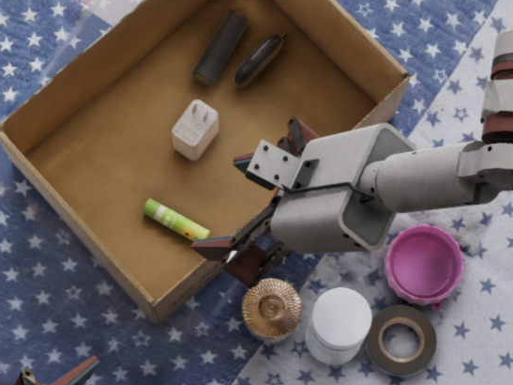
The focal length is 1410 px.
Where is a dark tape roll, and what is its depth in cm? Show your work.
Location: (376, 356)
Endpoints: (389, 374), (414, 308)
Apparent size = √((414 - 389)² + (374 - 308)²) = 71 px
True size ≈ 6.3 cm
Distance = focal length · true size / apparent size = 1410 · 6.3 / 71 = 125.1 cm
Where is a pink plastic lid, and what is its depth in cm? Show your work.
Location: (412, 267)
Endpoints: (410, 303), (437, 226)
Apparent size = √((437 - 410)² + (303 - 226)²) = 82 px
True size ≈ 7.2 cm
Distance = focal length · true size / apparent size = 1410 · 7.2 / 82 = 123.8 cm
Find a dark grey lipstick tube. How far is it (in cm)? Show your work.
Location: (236, 26)
Endpoints: (199, 82), (240, 13)
Apparent size = √((240 - 199)² + (82 - 13)²) = 80 px
True size ≈ 7.5 cm
Distance = focal length · true size / apparent size = 1410 · 7.5 / 80 = 132.2 cm
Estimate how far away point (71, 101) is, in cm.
127.7
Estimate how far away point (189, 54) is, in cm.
132.0
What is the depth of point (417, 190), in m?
0.907
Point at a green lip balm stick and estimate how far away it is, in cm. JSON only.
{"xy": [173, 217], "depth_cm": 126.2}
